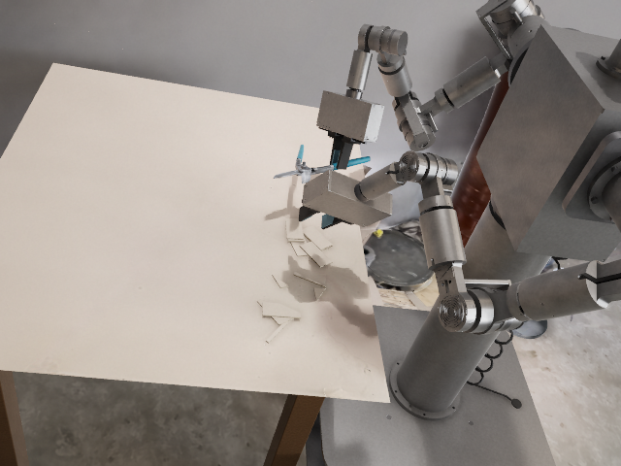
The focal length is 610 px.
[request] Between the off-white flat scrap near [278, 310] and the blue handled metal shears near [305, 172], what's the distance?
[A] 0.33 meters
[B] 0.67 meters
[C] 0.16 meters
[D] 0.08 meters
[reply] A
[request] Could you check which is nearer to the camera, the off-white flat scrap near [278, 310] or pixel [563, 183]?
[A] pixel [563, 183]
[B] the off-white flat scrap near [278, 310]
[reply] A
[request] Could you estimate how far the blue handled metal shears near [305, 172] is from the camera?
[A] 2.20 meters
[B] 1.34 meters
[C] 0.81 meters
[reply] B
